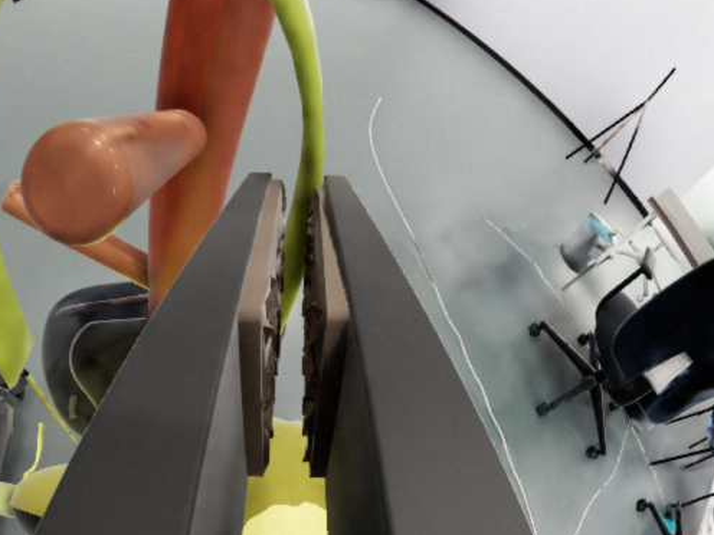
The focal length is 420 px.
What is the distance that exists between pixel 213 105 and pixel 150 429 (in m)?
0.12

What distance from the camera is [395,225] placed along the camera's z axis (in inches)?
70.53

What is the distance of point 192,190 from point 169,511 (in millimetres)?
140

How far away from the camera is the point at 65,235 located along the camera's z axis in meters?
0.04

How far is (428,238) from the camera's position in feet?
6.02

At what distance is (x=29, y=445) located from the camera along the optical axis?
0.75m

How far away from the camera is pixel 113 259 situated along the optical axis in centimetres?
18.1

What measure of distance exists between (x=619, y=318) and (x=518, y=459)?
0.68 meters

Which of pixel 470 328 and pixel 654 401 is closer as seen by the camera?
pixel 654 401

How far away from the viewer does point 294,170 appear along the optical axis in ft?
5.71

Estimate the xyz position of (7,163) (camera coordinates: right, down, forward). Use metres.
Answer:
(-1.324, -0.457, 1.178)

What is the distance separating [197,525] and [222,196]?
0.15m

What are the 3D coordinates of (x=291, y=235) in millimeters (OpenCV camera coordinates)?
(-14, -7, 87)

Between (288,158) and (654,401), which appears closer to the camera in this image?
(654,401)

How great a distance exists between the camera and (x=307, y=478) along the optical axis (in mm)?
97

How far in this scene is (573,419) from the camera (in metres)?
1.60

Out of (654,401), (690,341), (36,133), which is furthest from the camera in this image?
(36,133)

